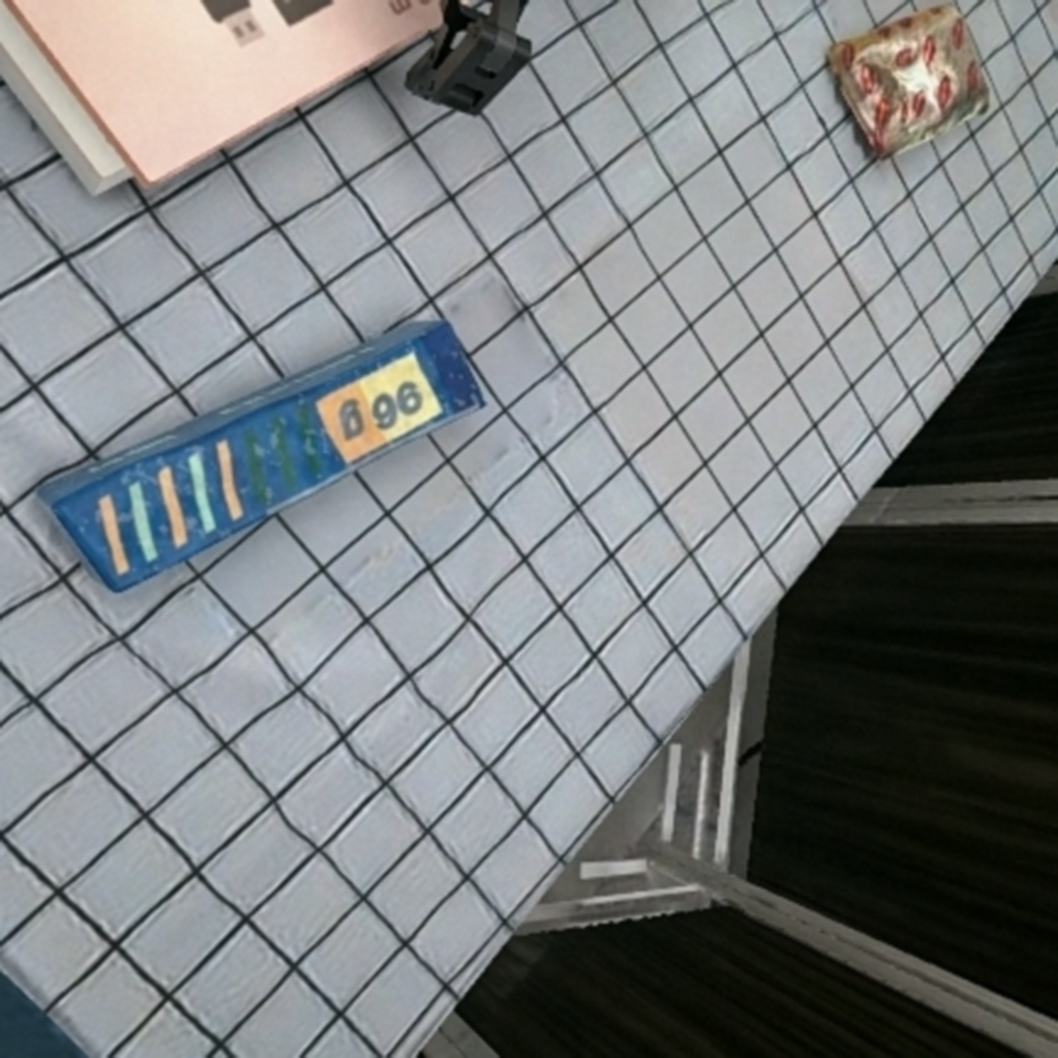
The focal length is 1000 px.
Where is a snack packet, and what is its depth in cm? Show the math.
Position in the image: (929, 69)
Edge pixels: (890, 22), (934, 136)
Span in the image = √((934 − 890)² + (136 − 22)²) = 122 px
Actual span ≈ 8.7 cm
Depth = focal length × actual span / span in the image = 1000 × 8.7 / 122 = 71.3 cm
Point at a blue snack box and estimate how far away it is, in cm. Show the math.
Position in the image: (287, 442)
Edge pixels: (68, 544), (469, 366)
Span in the image = √((469 − 68)² + (544 − 366)²) = 439 px
Actual span ≈ 20.6 cm
Depth = focal length × actual span / span in the image = 1000 × 20.6 / 439 = 46.9 cm
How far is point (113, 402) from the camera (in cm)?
47.4
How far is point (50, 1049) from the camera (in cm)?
46.0
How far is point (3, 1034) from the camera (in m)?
0.451
